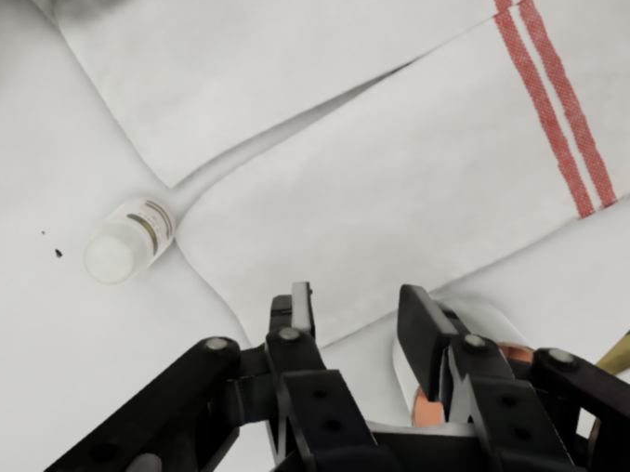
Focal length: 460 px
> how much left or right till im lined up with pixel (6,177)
21.7 cm left.
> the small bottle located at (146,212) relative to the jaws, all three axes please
11.2 cm left / 0.3 cm up / 12.4 cm forward.
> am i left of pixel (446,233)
Yes.
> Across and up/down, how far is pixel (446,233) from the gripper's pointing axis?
8.4 cm right / 1.6 cm down.
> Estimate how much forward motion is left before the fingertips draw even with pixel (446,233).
14.6 cm.
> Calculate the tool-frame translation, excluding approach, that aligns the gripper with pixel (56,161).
18.0 cm left / 3.1 cm up.
